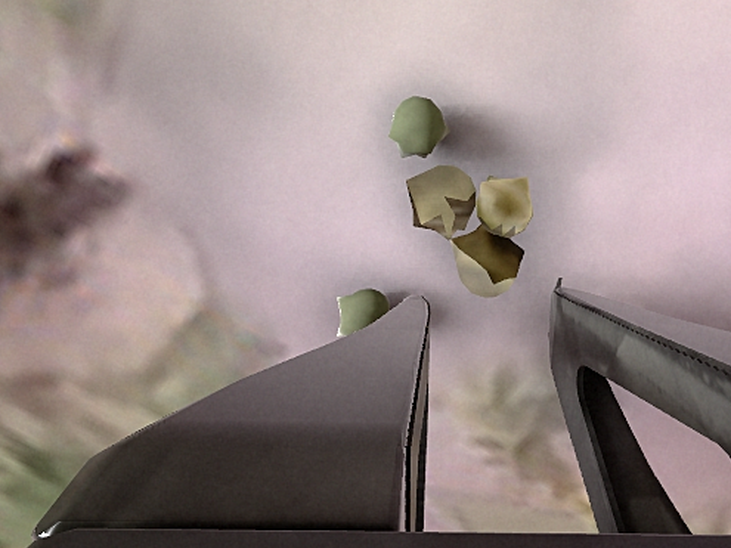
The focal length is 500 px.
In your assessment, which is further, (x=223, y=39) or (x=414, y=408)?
(x=223, y=39)

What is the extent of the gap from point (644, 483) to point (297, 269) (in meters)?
0.081

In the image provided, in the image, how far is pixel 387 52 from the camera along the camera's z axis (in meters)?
0.097

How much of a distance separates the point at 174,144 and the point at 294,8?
0.130 ft

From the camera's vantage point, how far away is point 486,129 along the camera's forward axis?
0.334 feet

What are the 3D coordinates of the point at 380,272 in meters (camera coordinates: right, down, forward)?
(0.005, -0.002, 0.120)

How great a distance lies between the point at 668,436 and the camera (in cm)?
13.2

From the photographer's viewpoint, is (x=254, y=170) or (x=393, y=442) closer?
(x=393, y=442)

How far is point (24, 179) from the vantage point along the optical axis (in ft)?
0.392

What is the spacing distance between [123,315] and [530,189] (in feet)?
0.339

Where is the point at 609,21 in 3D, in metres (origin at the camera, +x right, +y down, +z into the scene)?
(0.050, -0.052, 0.089)

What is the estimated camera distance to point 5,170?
119mm

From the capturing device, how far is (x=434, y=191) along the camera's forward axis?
0.318 feet

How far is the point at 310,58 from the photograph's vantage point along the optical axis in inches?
3.92

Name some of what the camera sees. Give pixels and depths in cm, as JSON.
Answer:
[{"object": "green seed pod", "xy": [427, 129], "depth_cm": 9.2}]

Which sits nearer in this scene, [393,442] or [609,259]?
[393,442]

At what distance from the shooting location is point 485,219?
10.0 centimetres

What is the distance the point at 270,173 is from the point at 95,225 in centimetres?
4.4
